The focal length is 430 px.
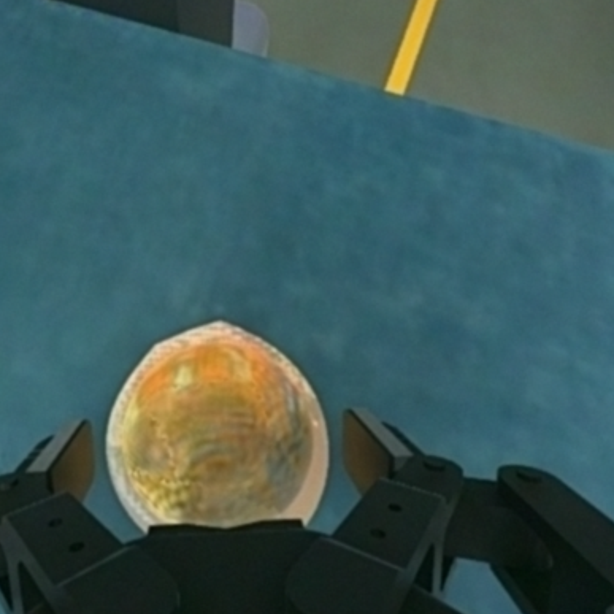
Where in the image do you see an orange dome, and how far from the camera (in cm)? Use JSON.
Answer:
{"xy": [226, 406], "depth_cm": 12.1}

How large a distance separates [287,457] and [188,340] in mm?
78

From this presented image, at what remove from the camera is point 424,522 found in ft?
0.26

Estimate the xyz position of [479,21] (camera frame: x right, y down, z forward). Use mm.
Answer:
(423, -793, 1411)

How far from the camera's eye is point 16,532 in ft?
0.20

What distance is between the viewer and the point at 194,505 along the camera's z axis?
0.382 feet

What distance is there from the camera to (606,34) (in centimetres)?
148.4

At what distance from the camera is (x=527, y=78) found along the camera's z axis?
1.38 metres

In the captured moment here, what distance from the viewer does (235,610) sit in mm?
61

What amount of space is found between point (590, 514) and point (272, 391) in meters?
0.08

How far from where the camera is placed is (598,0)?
59.95 inches

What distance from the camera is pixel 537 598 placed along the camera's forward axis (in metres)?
0.10

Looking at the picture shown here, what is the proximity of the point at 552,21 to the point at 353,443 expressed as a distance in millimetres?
1680

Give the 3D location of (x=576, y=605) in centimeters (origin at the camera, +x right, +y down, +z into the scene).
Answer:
(4.2, 5.2, 8.3)
